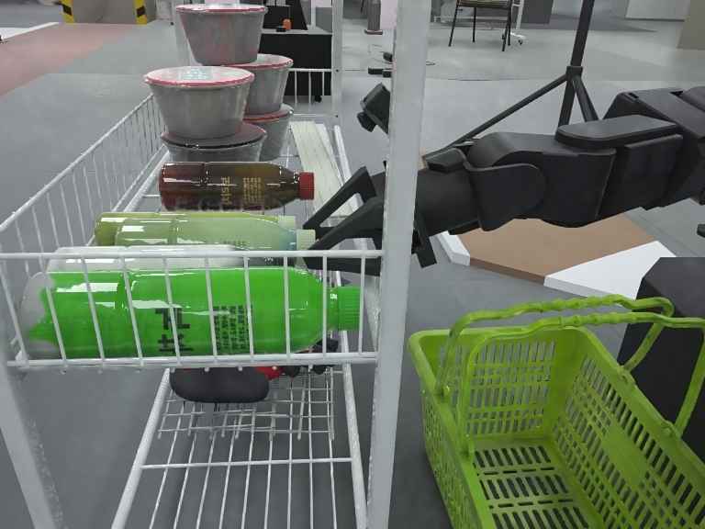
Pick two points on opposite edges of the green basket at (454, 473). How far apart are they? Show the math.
Actual span ≈ 30.1 cm
Opposite edges: (422, 411), (691, 411)
Span in the image = 691 - 422 = 269 px
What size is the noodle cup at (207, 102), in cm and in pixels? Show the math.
Actual span ≈ 9.8 cm
Opposite edges: (157, 102), (245, 102)
Span in the image = 245 - 157 = 88 px
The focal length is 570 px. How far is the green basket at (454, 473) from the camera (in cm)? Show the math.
Distance = focal length × actual span / span in the image = 570 × 30.1 / 269 = 63.8 cm
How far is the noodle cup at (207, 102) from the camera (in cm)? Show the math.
Distance = focal length × actual span / span in the image = 570 × 9.8 / 88 = 63.5 cm
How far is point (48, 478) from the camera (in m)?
0.409
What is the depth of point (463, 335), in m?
0.765
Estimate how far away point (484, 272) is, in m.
1.315
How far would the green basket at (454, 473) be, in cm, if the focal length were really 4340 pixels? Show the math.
Distance = focal length × actual span / span in the image = 4340 × 30.1 / 269 = 485.6 cm
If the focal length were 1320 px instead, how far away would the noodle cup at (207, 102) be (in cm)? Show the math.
Distance = focal length × actual span / span in the image = 1320 × 9.8 / 88 = 147.0 cm
